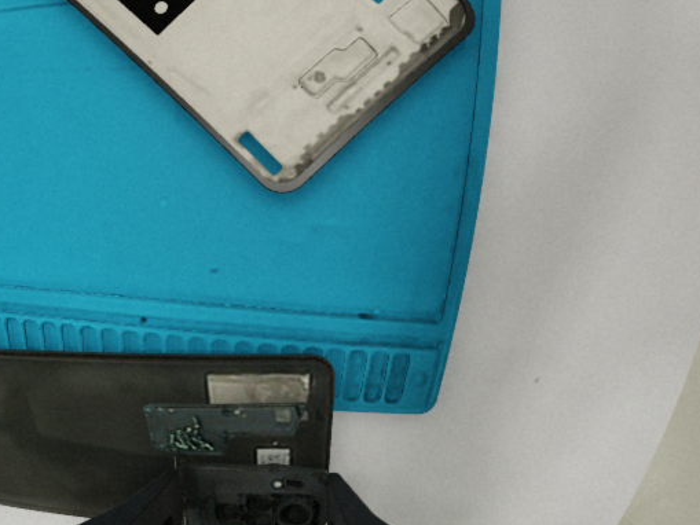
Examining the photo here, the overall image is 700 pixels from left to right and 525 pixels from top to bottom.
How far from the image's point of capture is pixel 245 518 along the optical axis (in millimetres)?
125

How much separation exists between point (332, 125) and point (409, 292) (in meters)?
0.049

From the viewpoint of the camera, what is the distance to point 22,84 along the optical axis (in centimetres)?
9.6

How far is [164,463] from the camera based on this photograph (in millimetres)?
129

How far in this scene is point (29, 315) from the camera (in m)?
0.110

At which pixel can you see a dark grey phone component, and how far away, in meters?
[204,422], 0.123 meters

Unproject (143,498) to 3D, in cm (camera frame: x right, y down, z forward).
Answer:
(-4.9, 5.7, 9.6)

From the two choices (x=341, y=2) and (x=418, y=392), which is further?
(x=418, y=392)

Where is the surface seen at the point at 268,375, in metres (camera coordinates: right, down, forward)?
(-0.022, 0.031, 0.124)

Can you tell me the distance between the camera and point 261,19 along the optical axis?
0.101m

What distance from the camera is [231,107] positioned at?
0.105m

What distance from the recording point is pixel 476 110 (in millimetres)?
118

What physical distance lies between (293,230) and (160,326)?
0.146 feet

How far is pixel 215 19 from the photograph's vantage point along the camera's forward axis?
9.9 cm

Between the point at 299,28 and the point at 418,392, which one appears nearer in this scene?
the point at 299,28

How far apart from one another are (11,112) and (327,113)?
8.4cm

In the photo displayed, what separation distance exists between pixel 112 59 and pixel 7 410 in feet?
0.364
